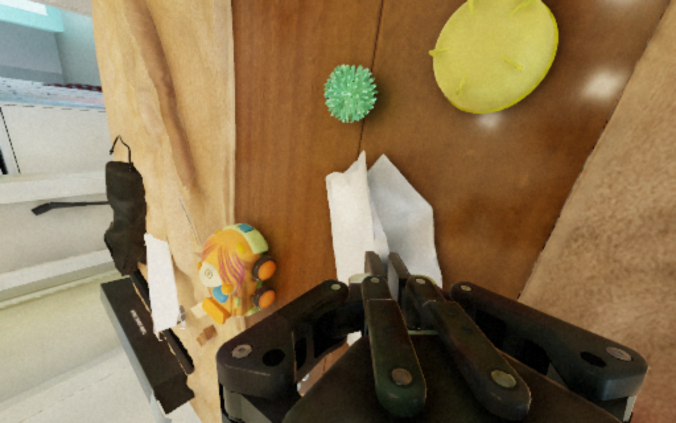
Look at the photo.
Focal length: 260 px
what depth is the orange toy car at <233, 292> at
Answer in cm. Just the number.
31.6
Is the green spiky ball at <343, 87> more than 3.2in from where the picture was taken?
yes
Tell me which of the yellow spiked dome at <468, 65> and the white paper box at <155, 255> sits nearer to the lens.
yellow spiked dome
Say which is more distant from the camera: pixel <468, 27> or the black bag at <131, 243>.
black bag at <131, 243>
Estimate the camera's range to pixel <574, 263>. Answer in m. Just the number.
0.144
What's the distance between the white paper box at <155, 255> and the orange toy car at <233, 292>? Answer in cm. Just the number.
26.3
